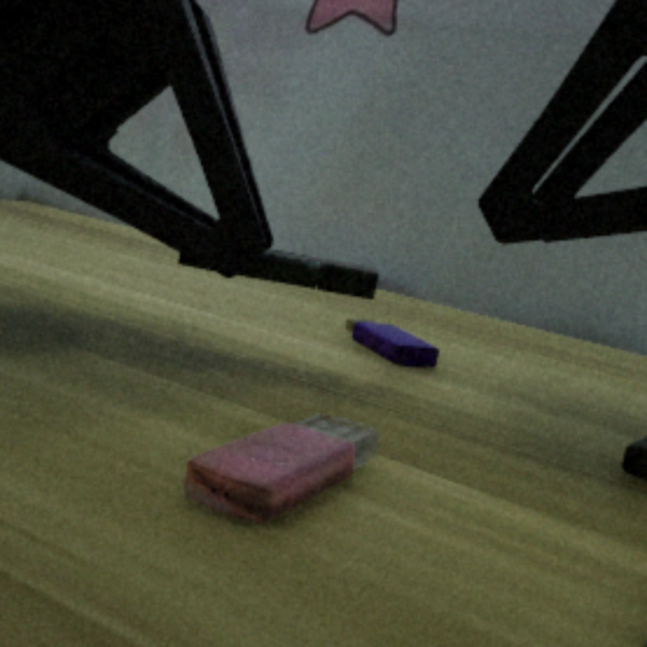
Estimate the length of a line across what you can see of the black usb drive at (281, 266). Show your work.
True size: about 2.0 cm
Edge pixels: (252, 261), (319, 274)
Size in pixels = sqrt((319 - 252)^2 + (274 - 261)^2) = 68 px
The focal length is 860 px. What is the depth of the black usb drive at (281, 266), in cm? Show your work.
Distance = focal length * true size / size in pixels = 860 * 2.0 / 68 = 25.3 cm
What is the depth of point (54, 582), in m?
0.122
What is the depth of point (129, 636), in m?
0.112
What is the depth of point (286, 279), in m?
0.249
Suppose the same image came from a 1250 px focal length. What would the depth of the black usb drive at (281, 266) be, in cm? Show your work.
Distance = focal length * true size / size in pixels = 1250 * 2.0 / 68 = 36.8 cm
